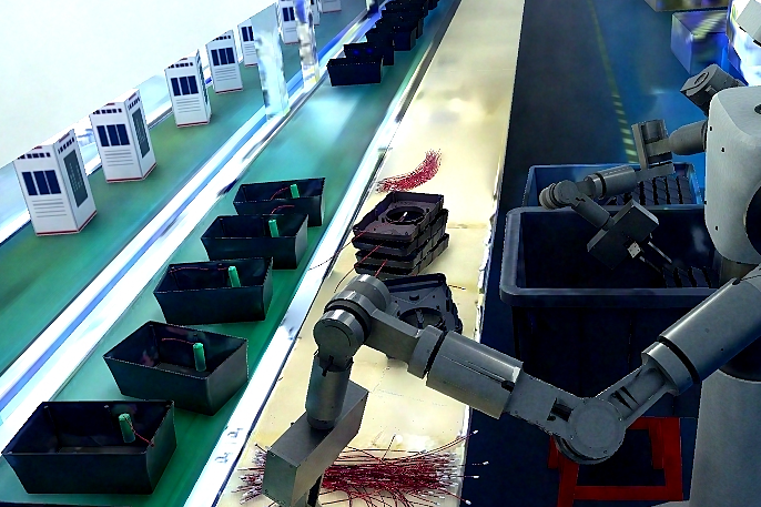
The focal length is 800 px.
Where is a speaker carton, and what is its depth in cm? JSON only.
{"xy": [138, 161], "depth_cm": 288.9}
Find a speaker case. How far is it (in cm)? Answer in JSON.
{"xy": [120, 432], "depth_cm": 154.7}
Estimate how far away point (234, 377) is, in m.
1.668
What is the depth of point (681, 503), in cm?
203.5
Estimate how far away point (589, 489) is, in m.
2.220
